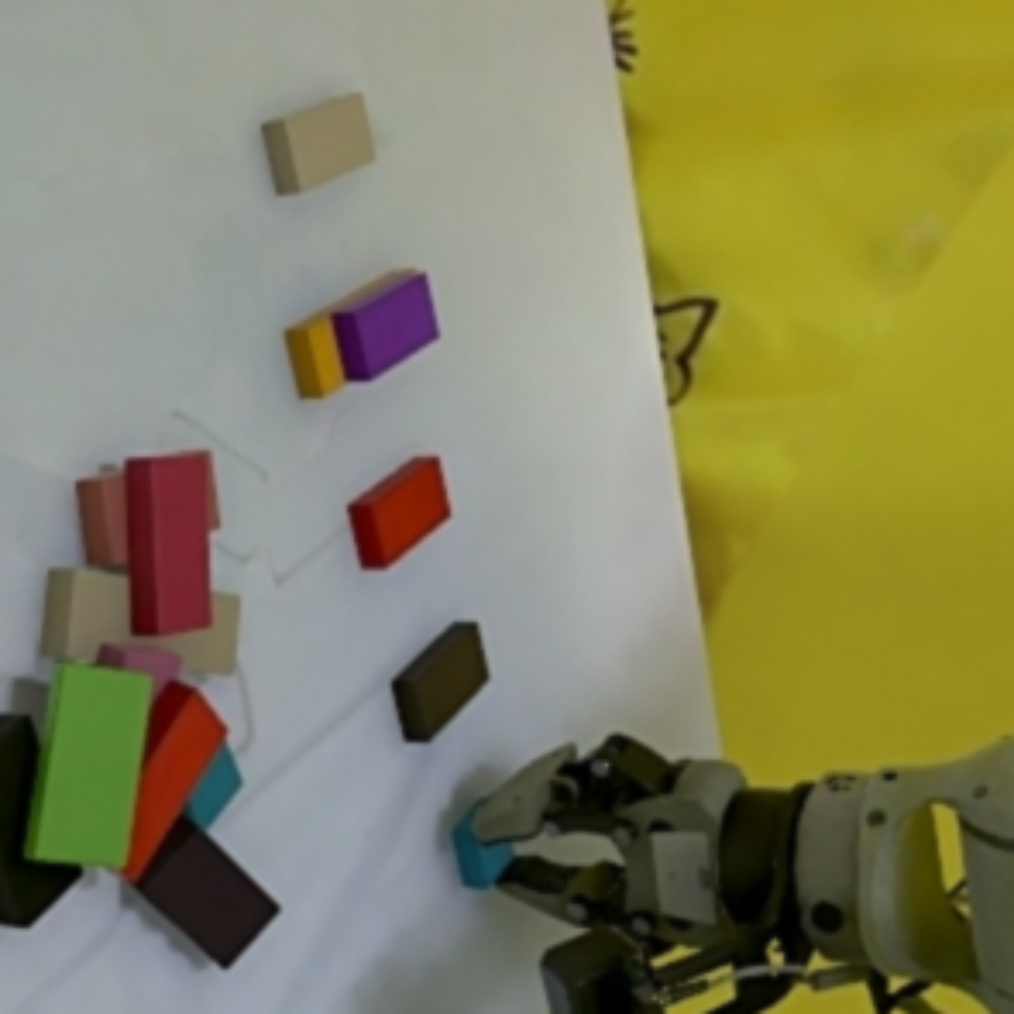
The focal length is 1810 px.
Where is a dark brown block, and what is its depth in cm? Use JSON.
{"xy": [427, 706], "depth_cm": 76.4}
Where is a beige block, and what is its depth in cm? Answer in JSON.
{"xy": [324, 139], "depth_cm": 71.9}
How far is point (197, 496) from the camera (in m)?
0.617
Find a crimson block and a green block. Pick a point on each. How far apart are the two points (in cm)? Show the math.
Crimson block: at (170, 565), depth ≈ 60.2 cm
Green block: at (101, 775), depth ≈ 55.7 cm
Difference across the image ≈ 6.2 cm
Depth difference = 60.2 - 55.7 = 4.5 cm
Total distance = √(difference across the image² + depth difference²) = √(6.2² + 4.5²) = 7.7 cm
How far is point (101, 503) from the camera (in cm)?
59.7
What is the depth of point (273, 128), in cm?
70.0
